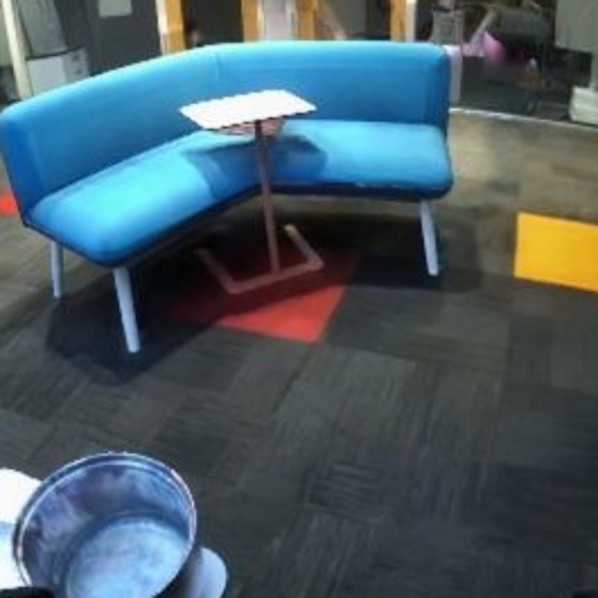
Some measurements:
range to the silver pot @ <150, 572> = 0.50 m
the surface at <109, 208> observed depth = 1.69 m
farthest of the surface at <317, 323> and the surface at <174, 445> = the surface at <317, 323>
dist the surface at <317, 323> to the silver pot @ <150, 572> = 1.41 m
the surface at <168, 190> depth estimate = 1.75 m
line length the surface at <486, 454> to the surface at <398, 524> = 0.32 m
